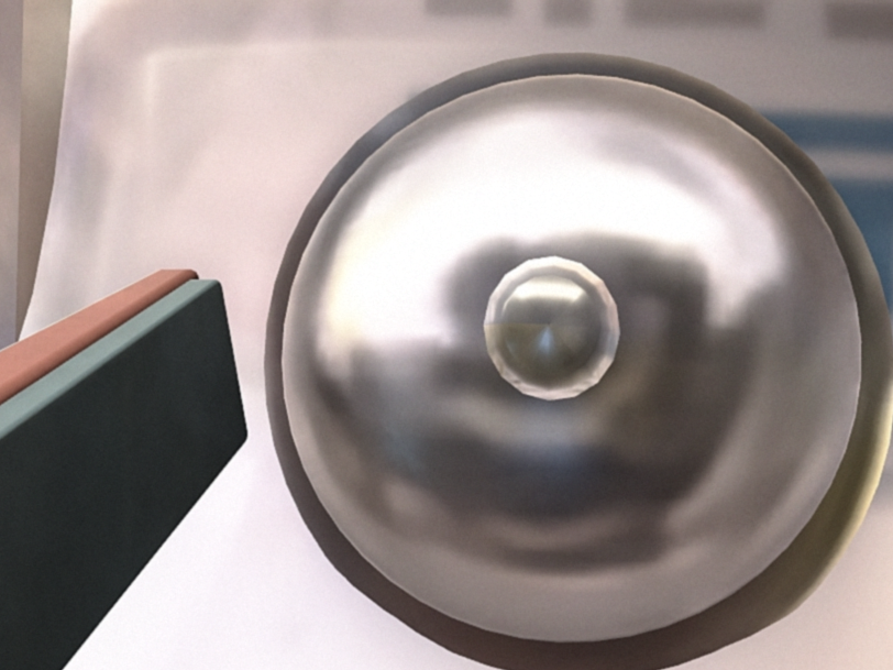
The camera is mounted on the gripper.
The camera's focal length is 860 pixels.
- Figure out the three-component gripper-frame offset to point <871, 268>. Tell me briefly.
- 0.038 metres to the right, 0.005 metres up and 0.010 metres forward, gripper frame.
